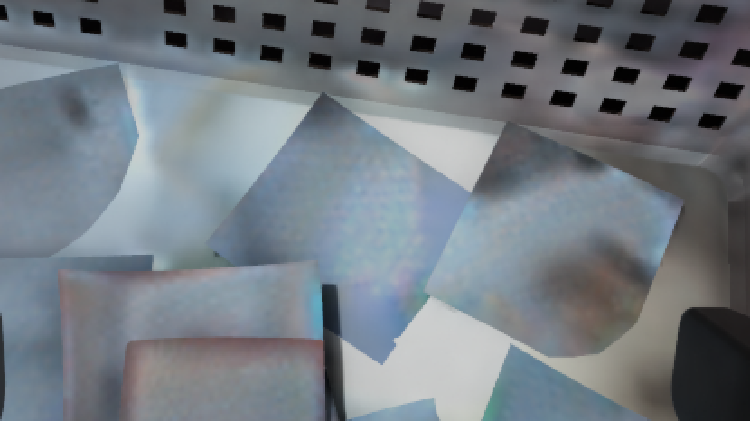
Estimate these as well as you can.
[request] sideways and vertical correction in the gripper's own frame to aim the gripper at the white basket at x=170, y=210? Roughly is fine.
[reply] left by 3 cm, then down by 5 cm
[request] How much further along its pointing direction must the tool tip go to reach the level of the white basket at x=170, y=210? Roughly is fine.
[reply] 16 cm
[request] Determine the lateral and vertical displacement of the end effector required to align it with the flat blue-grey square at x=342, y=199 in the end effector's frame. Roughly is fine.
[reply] right by 1 cm, then down by 5 cm
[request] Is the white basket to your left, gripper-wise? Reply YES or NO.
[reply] YES
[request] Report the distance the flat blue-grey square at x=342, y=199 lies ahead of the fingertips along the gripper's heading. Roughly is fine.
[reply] 16 cm
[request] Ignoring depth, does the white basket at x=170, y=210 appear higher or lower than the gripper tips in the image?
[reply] higher
